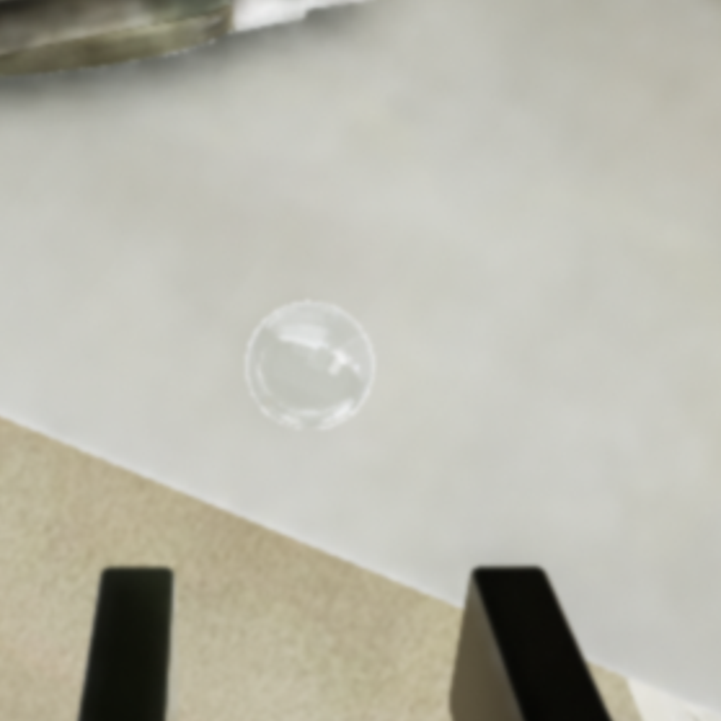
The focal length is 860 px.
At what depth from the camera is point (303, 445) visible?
134mm

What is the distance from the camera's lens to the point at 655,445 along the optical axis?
144 mm

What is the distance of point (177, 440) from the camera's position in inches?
5.13

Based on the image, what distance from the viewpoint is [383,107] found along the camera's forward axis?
13.5cm

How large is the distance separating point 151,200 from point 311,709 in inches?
30.92

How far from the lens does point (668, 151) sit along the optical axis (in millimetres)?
143

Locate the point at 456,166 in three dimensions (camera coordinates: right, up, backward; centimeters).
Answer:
(1.4, 3.1, -13.7)

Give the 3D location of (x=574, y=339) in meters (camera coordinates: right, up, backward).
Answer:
(0.032, 0.004, -0.141)

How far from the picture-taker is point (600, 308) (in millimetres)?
142

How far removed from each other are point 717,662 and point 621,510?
2.7cm

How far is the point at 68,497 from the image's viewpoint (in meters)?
0.787

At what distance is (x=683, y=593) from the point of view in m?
0.145
